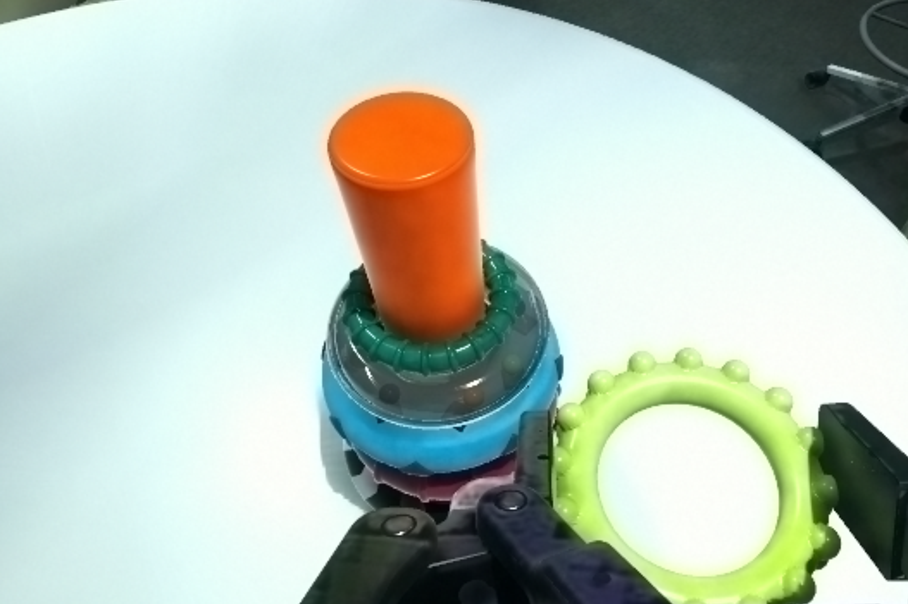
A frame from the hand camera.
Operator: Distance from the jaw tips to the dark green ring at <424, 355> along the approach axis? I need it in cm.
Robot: 6.1 cm
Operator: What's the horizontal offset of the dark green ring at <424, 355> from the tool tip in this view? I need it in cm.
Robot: left 7.2 cm
